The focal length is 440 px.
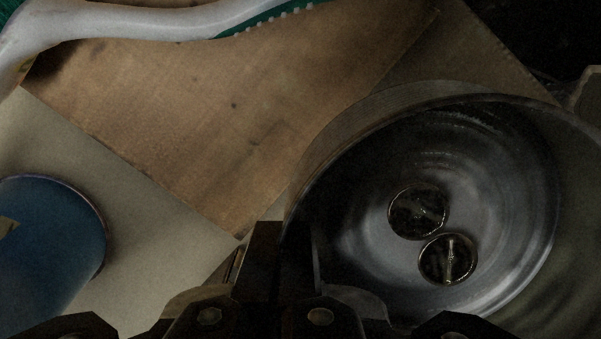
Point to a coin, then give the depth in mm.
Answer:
(404,216), 127 mm

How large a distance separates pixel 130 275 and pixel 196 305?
0.195 meters

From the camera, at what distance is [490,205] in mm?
129

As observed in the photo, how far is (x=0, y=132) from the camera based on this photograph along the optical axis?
217 millimetres

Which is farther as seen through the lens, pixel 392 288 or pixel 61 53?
pixel 61 53

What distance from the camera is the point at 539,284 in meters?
0.134

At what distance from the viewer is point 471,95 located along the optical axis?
86mm

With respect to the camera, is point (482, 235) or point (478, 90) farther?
point (482, 235)

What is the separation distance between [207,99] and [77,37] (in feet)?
0.176

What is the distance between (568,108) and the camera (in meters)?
0.197

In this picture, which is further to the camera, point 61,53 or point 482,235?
point 61,53

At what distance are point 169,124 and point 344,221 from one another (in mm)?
100

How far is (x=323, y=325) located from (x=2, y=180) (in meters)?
0.218

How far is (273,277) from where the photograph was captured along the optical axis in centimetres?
8.5

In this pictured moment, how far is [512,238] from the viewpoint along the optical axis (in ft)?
0.434

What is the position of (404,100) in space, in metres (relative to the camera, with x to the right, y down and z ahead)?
(0.024, -0.016, 0.099)

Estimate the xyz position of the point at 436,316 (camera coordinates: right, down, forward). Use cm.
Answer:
(2.0, 2.2, 6.6)

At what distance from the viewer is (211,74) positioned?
184 millimetres
